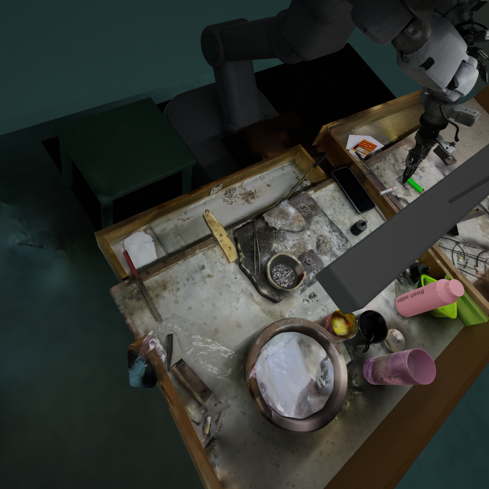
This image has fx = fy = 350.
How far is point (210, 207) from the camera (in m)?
1.096
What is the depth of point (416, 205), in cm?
34.5
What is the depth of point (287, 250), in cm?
92.9
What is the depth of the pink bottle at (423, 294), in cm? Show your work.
True size ≈ 6.4 cm
Endpoints: (421, 286), (429, 310)
Apparent size = sqrt((429 - 421)^2 + (310 - 286)^2) = 25 px
Distance = focal length * true size / apparent size = 350 * 6.4 / 25 = 89.6 cm
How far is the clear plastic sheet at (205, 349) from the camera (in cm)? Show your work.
True size ≈ 19.6 cm
Endpoints: (163, 321), (234, 368)
Apparent size = sqrt((234 - 163)^2 + (368 - 321)^2) = 85 px
Distance = focal length * true size / apparent size = 350 * 19.6 / 85 = 80.7 cm
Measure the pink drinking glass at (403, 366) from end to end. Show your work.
True size ≈ 17.9 cm
Endpoints: (362, 367), (435, 366)
Apparent size = sqrt((435 - 362)^2 + (367 - 366)^2) = 73 px
